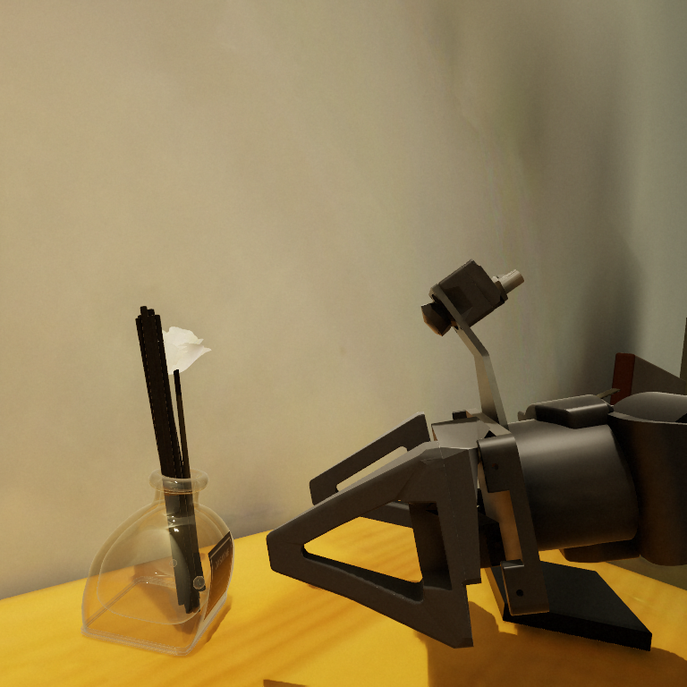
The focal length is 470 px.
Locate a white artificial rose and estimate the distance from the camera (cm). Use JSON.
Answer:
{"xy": [182, 346], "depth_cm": 24.9}

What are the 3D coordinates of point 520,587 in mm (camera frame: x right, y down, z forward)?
(63, 87, 166)

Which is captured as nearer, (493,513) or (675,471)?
(675,471)

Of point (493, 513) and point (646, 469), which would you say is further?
point (493, 513)

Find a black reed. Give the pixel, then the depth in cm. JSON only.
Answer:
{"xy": [156, 408], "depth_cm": 23.0}

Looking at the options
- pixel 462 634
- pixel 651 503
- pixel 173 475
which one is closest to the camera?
pixel 462 634

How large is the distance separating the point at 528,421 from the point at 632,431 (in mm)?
44

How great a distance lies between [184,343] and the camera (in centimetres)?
24.8

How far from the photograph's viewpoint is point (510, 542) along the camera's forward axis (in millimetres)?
188

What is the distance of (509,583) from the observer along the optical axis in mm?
166

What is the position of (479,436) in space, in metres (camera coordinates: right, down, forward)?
(0.055, 0.038, 0.187)

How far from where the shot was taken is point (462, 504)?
0.157m

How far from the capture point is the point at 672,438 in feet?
0.570

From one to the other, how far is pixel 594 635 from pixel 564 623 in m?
0.017

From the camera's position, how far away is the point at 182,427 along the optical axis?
24.5 centimetres

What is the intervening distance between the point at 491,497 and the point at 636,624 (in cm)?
13.5

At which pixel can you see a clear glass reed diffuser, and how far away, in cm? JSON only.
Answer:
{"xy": [139, 604], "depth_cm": 20.3}

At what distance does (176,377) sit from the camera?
0.837ft

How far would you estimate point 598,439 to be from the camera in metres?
0.193
